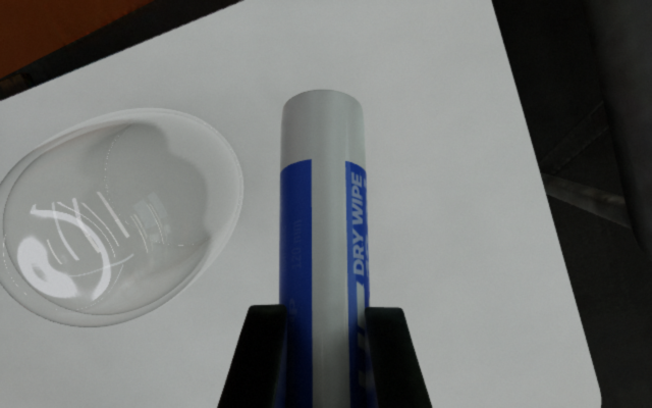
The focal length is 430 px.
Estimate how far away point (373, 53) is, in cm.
23.5
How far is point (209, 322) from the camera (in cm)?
27.8
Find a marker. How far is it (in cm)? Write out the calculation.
Position in the image: (336, 157)
Endpoints: (279, 248), (368, 248)
Span in pixels = 368 - 279 = 89 px
Actual span ≈ 1.7 cm
Depth = focal length · actual span / span in pixels = 430 · 1.7 / 89 = 8.2 cm
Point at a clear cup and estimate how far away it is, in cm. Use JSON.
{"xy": [70, 203], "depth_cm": 13.5}
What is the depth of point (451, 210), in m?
0.26
